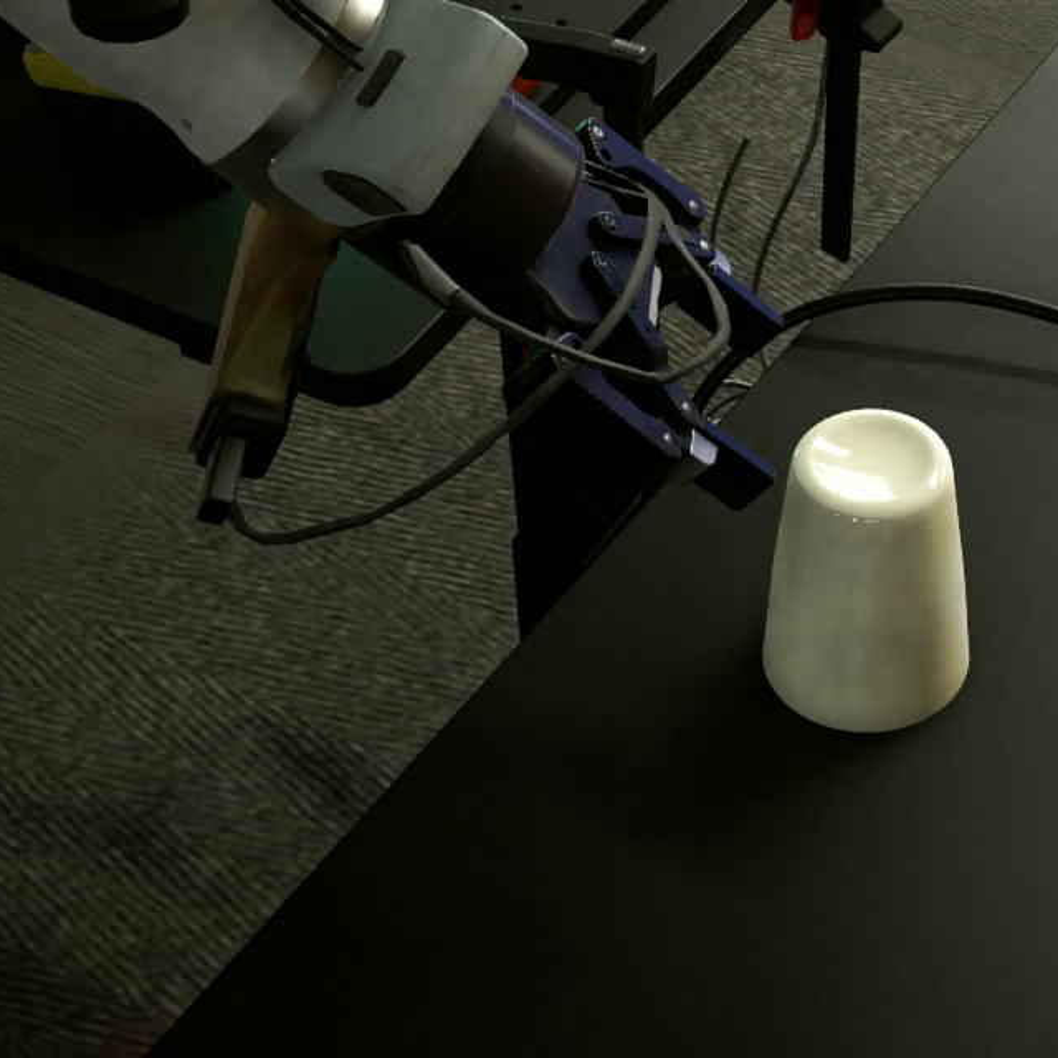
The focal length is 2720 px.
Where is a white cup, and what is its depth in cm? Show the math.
Position in the image: (905, 650)
Edges: (865, 409), (865, 732)
Size in pixels = 732 - 409 = 323 px
Real size ≈ 12.5 cm
Depth = focal length × real size / size in pixels = 2720 × 12.5 / 323 = 105.3 cm
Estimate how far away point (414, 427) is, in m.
2.249
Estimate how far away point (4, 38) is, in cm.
128.6
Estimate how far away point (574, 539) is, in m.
1.544
